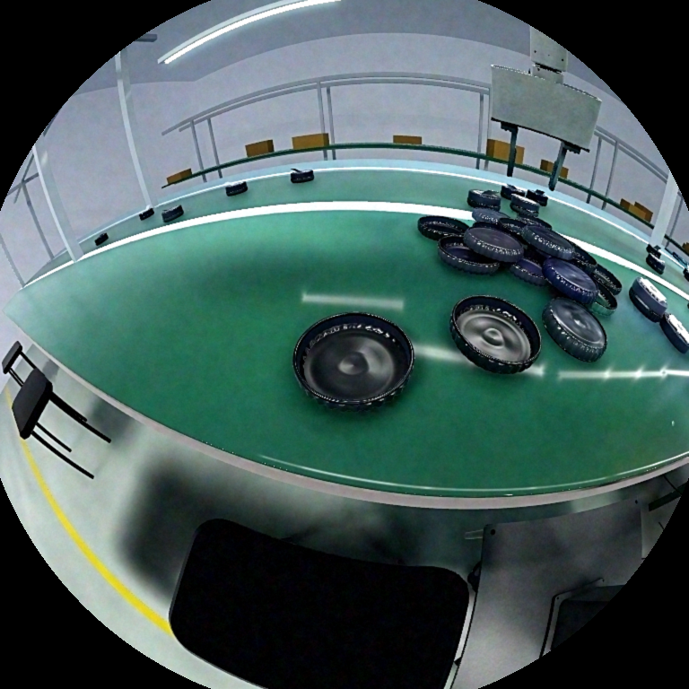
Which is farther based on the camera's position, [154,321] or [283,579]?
[283,579]

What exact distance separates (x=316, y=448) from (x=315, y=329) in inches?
2.33

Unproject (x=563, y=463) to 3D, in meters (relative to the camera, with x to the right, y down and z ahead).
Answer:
(0.096, 0.052, 0.074)

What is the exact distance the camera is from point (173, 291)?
0.191 meters

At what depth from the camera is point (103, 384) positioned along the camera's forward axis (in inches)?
4.74

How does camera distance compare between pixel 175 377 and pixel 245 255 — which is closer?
pixel 175 377

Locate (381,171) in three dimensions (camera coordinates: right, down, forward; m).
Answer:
(0.097, -0.452, 0.556)

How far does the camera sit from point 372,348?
0.127 metres

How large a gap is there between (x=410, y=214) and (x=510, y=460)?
27.9 centimetres

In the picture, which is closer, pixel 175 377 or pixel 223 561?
pixel 175 377

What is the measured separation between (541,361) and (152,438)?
126.5 cm

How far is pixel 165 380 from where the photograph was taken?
0.121m

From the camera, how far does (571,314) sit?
0.123 m

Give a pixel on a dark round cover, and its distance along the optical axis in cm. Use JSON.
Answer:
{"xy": [575, 335], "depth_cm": 11.0}

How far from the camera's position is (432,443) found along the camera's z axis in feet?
0.300

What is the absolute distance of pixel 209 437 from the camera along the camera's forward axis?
0.321 feet

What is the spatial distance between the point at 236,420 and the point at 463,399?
102mm

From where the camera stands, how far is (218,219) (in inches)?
13.16

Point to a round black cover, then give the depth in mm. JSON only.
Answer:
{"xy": [380, 360], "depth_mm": 122}
